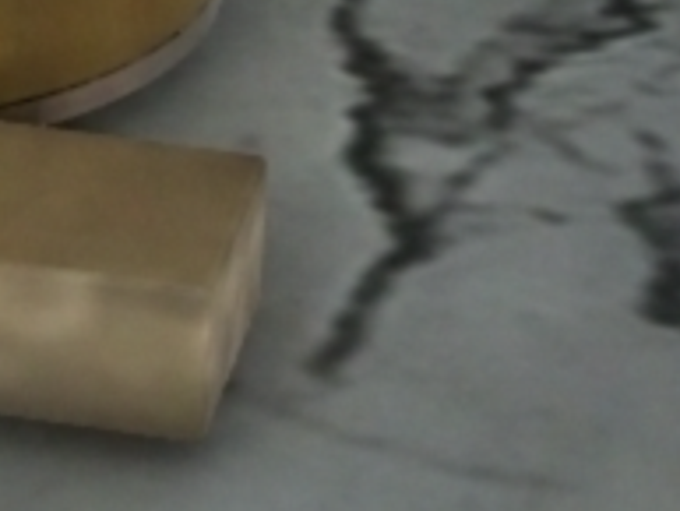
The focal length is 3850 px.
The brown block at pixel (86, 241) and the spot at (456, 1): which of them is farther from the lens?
I think the spot at (456, 1).
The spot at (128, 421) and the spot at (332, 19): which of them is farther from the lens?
I think the spot at (332, 19).
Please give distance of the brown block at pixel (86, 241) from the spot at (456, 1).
roughly 93 mm
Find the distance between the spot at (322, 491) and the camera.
I'd say 314 mm.
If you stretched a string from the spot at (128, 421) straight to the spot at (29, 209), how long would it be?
Roughly 20 mm.
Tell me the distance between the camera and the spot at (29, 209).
About 321 mm.
